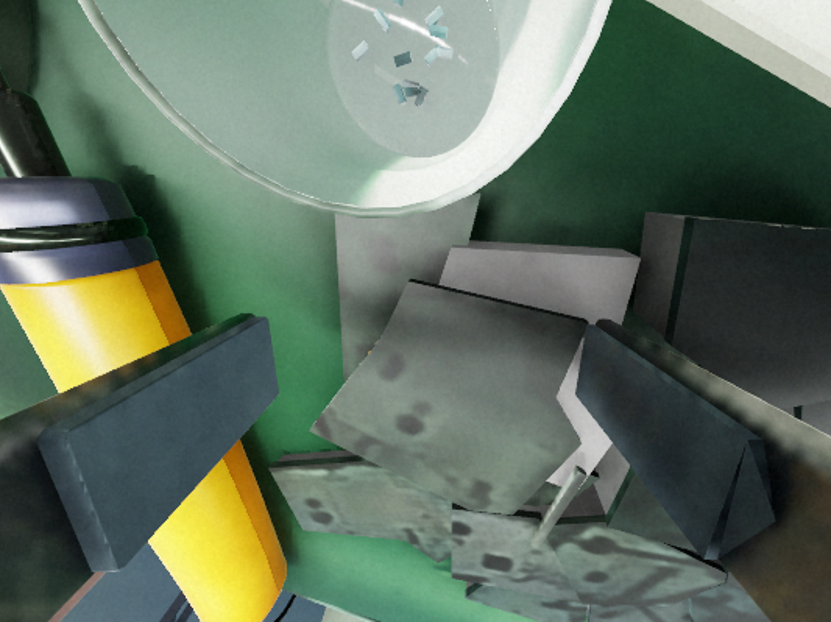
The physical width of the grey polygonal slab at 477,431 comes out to 2.9 inches.
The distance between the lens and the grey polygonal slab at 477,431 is 4.0 inches.
